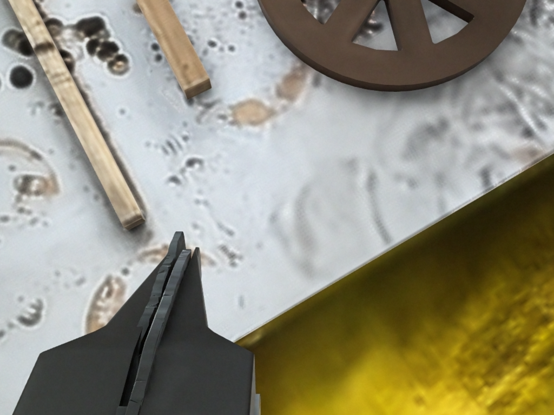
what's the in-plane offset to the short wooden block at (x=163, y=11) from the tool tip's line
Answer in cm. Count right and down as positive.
(-3.5, 0.0)

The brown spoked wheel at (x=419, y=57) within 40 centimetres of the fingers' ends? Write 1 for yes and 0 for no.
1

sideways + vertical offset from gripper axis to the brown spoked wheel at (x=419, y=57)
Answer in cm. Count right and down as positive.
(7.9, 1.8)

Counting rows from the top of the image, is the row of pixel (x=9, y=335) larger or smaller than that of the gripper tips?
larger

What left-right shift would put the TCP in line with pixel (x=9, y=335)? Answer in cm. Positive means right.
-9.6

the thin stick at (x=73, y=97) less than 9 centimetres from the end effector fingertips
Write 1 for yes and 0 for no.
0

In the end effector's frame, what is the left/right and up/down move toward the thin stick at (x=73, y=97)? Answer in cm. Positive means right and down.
(-7.4, 3.2)

